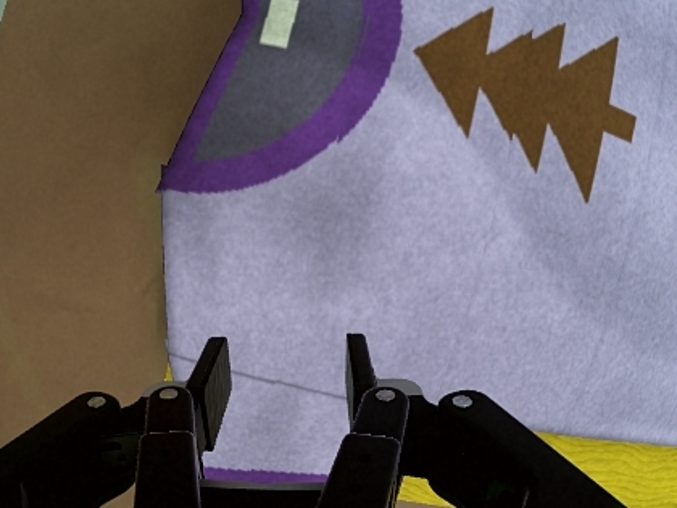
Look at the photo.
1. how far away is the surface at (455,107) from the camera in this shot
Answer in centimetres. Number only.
19.0
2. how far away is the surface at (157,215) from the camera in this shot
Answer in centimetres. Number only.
27.1
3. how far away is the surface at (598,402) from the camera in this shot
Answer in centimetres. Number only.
21.6
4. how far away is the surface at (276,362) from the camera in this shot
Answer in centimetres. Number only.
20.6
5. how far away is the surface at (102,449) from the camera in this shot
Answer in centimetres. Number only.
10.3
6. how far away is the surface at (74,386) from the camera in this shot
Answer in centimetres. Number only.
28.8
